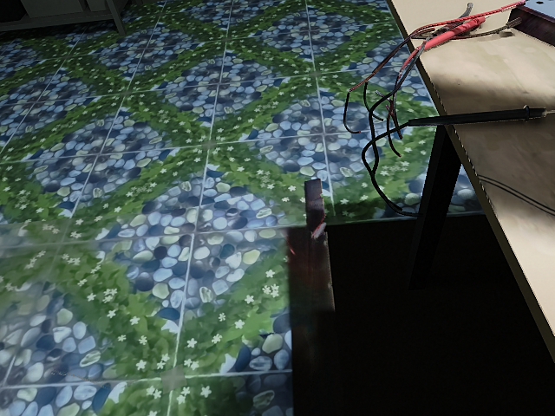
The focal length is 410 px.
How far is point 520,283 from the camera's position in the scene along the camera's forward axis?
0.245 meters

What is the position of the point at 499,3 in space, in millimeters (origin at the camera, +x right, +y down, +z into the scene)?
(256, -235, 475)

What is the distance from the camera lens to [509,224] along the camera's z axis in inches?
10.40

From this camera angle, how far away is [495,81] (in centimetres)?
37.3

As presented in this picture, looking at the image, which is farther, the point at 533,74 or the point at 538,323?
the point at 533,74

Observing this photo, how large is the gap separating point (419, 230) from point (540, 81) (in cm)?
52.2

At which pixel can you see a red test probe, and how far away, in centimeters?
[454,32], 42.5 centimeters

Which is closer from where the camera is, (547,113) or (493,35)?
(547,113)

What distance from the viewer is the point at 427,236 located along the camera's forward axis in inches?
33.42

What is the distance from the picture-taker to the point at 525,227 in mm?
262

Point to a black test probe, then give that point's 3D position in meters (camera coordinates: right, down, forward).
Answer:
(447, 120), at (0.137, -0.071, 0.334)

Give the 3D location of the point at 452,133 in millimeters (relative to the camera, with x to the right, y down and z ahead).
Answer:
(144, -61, 339)

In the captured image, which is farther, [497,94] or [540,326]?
[497,94]

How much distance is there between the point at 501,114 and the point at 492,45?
0.433 ft

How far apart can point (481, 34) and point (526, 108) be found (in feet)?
0.460

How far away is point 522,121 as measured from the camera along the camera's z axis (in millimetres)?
331

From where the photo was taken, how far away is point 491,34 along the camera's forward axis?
421mm

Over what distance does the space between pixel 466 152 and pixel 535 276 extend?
0.111 metres

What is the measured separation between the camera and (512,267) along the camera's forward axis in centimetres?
25.3
